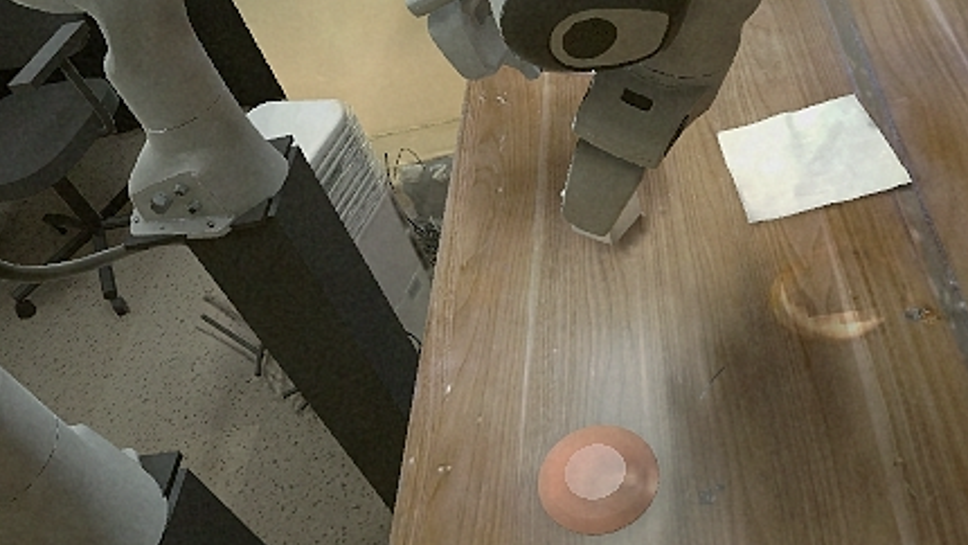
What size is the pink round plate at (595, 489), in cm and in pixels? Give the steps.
True size: about 9.8 cm
Opposite edges: (538, 480), (659, 480)
Size in the image = 659 - 538 = 121 px
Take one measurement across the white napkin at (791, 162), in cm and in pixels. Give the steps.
True size: about 15.1 cm
Opposite edges: (734, 179), (884, 137)
Size in the image = sqrt((884 - 734)^2 + (179 - 137)^2) = 156 px
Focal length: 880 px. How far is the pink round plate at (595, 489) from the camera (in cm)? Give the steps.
Distance = focal length * true size / size in the image = 880 * 9.8 / 121 = 71.3 cm
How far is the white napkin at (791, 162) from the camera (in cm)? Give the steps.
Distance = focal length * true size / size in the image = 880 * 15.1 / 156 = 85.2 cm
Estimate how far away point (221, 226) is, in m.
1.101
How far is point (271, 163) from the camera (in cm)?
113.0
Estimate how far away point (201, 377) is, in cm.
224.7
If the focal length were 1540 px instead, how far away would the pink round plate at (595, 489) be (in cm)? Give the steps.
Distance = focal length * true size / size in the image = 1540 * 9.8 / 121 = 124.7 cm
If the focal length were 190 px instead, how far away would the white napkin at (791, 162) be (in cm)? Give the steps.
Distance = focal length * true size / size in the image = 190 * 15.1 / 156 = 18.4 cm
